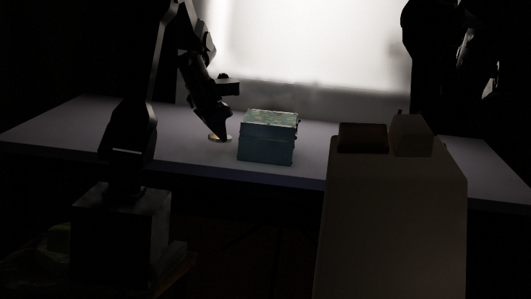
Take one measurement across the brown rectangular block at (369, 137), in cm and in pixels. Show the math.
Actual size ≈ 6.2 cm
Opposite edges: (338, 137), (388, 138)
Size in the image = √((388 − 338)² + (138 − 137)²) = 50 px
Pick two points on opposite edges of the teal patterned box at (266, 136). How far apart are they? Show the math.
Actual size ≈ 12.2 cm
Opposite edges: (239, 133), (294, 140)
Size in the image = √((294 − 239)² + (140 − 133)²) = 55 px
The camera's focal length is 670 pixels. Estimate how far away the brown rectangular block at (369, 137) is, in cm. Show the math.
Depth = focal length × actual size / size in the image = 670 × 6.2 / 50 = 83.1 cm
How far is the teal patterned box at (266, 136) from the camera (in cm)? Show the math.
Depth = focal length × actual size / size in the image = 670 × 12.2 / 55 = 148.6 cm
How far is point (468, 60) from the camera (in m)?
1.30
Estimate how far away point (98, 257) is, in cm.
115.4
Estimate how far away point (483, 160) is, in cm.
172.8
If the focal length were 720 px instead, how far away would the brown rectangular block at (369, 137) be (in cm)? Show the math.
Depth = focal length × actual size / size in the image = 720 × 6.2 / 50 = 89.3 cm
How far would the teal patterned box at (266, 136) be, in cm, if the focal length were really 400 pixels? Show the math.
Depth = focal length × actual size / size in the image = 400 × 12.2 / 55 = 88.7 cm
